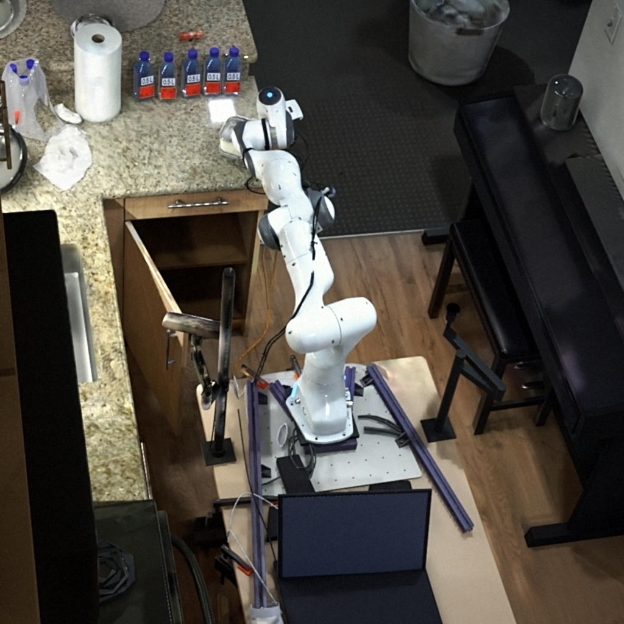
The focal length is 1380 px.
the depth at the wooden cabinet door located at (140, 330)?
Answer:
About 4.62 m.
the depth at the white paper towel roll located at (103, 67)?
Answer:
About 4.27 m.
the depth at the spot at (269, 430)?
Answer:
About 3.91 m.
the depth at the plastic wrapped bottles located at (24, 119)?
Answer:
About 4.33 m.
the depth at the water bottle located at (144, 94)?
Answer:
About 4.50 m.
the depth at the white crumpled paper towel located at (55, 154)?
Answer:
About 4.32 m.
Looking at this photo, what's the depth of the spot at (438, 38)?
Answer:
About 5.86 m.
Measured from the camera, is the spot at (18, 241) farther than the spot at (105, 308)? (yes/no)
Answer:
No.
